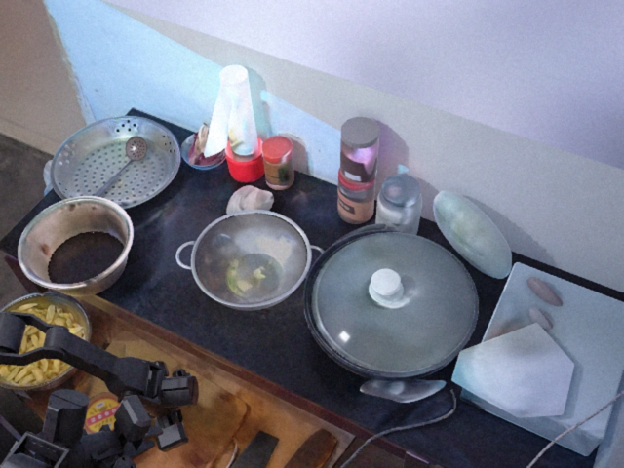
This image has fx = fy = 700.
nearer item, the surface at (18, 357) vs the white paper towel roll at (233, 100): surface at (18, 357)
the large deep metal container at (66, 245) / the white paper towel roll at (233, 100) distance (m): 0.5
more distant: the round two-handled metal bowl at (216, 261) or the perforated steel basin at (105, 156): perforated steel basin
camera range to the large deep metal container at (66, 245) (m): 1.6
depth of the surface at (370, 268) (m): 1.4
